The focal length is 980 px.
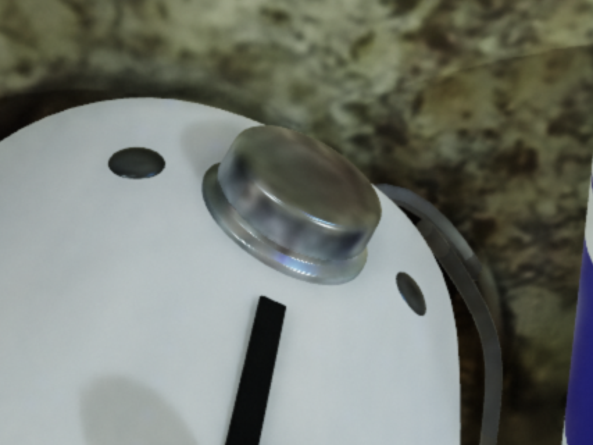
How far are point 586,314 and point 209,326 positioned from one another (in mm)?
117

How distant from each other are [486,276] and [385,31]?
0.097 meters

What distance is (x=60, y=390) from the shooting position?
188 millimetres

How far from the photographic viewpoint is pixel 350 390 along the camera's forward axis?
8.60 inches

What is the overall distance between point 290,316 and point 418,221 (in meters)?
0.114

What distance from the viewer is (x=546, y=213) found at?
323 millimetres

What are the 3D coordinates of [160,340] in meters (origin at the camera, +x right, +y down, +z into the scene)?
(-0.028, 0.024, 0.203)

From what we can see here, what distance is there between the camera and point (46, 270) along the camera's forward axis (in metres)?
0.215

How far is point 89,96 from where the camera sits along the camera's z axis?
0.313 meters

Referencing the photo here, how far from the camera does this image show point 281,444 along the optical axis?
196mm

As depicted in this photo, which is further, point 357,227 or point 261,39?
point 261,39

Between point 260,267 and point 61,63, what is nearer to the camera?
point 260,267

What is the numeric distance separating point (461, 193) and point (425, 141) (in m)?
0.023

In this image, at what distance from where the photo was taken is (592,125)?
30.6 cm

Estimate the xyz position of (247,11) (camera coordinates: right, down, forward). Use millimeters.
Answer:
(-14, -63, 295)

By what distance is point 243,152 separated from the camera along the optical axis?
23.9 cm

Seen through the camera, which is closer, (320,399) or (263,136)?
(320,399)

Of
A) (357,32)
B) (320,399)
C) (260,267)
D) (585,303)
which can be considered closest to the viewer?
(320,399)

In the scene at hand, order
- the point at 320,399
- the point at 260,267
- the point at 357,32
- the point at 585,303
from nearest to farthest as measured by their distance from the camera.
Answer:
the point at 320,399 → the point at 260,267 → the point at 585,303 → the point at 357,32

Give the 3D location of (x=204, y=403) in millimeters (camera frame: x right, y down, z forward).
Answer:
(-18, 36, 195)

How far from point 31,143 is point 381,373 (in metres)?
0.112

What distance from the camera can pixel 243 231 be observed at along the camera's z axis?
0.235 meters

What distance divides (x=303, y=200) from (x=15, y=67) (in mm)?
125
